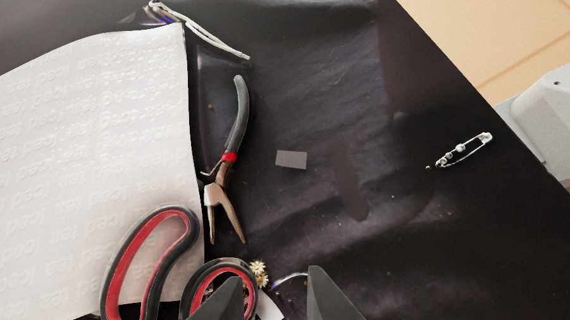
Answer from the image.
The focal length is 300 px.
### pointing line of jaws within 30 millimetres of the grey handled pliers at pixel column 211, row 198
no

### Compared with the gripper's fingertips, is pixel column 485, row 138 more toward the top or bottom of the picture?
Pixel column 485, row 138 is nearer the top of the picture than the gripper's fingertips.

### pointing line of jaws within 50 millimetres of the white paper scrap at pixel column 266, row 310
no

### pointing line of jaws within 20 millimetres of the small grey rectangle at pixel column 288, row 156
yes

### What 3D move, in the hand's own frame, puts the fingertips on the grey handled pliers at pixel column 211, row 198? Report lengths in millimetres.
Move the gripper 46 millimetres left, 31 millimetres down and 115 millimetres forward.

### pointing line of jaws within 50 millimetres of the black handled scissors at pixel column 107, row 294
no

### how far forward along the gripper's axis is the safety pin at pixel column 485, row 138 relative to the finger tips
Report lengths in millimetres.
Still 116 millimetres.

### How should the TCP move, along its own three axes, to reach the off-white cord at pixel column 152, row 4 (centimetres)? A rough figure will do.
In the end effector's own frame, reaching the off-white cord at pixel column 152, row 4 takes a move of 11 centimetres left, 9 centimetres up and 21 centimetres forward.

